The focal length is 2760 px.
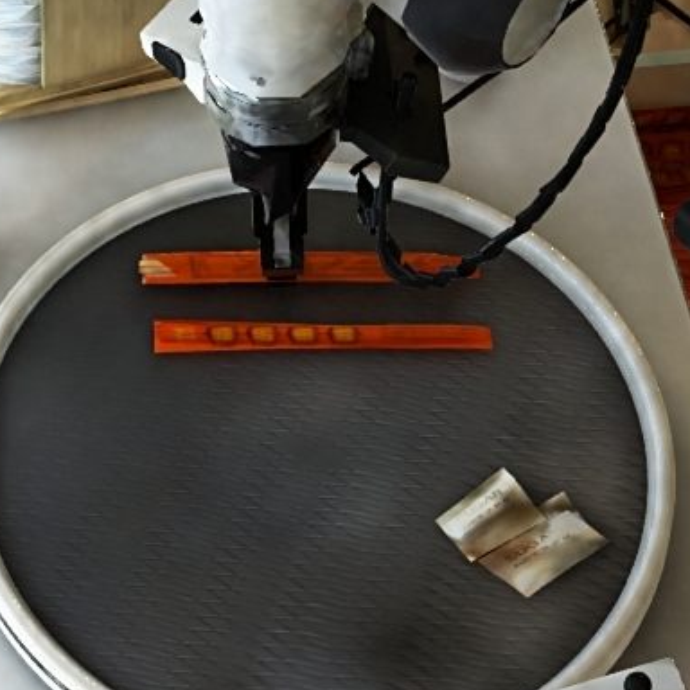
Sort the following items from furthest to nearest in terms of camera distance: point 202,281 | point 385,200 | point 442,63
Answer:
point 202,281 → point 385,200 → point 442,63

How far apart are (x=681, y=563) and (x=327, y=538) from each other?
0.23 metres

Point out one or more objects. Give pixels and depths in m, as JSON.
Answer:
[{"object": "pack", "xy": [363, 265], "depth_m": 1.823}]

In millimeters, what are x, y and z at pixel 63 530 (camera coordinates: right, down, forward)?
(-174, 115, 1714)

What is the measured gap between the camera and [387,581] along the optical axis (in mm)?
1709

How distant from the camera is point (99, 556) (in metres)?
1.71

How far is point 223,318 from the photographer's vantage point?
1812 millimetres

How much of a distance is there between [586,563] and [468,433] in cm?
11.7

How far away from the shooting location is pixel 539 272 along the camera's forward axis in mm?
1851

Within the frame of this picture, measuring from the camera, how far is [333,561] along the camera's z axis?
5.626ft

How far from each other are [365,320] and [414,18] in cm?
29.8

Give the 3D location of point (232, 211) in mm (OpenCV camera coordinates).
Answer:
(-76, -90, 1862)

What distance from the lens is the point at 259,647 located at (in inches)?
66.05

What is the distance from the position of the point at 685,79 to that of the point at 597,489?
46.1cm

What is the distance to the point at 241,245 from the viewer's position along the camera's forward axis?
184.7 cm

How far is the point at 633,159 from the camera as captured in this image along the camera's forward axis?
1.94 m

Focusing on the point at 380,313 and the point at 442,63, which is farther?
the point at 380,313

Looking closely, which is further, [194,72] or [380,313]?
[380,313]
